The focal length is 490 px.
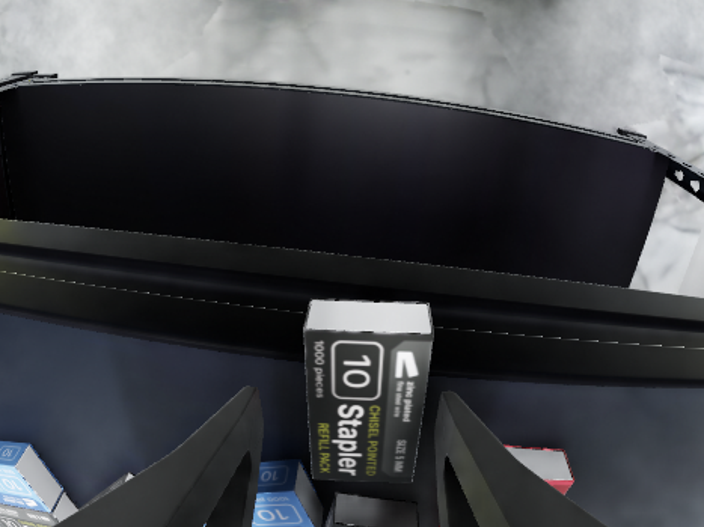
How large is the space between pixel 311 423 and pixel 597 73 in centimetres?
65.9

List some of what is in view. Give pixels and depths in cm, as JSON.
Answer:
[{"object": "blue staple box", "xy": [6, 475], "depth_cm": 14.2}, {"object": "black staple box", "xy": [353, 395], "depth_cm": 11.0}]

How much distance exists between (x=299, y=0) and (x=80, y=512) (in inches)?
25.03

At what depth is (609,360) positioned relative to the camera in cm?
13.0

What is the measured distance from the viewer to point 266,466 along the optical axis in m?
0.139

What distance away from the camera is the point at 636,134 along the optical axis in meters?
0.601

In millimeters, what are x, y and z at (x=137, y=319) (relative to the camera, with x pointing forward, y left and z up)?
(126, 59, -15)

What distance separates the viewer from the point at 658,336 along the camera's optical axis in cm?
14.9

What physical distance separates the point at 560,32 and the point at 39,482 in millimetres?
695

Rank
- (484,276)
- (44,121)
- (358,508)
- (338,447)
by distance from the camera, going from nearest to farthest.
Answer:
(338,447), (358,508), (484,276), (44,121)

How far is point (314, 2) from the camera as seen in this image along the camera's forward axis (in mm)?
570

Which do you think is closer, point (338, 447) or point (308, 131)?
point (338, 447)

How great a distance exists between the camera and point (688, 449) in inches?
5.38

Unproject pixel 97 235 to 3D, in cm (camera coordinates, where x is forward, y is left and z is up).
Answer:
(16.8, 9.5, 1.1)

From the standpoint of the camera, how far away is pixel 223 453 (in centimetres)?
8.0

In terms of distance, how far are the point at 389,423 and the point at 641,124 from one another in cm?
69.0

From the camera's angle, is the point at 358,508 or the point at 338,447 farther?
the point at 358,508

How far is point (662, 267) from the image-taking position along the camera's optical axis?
0.715 meters
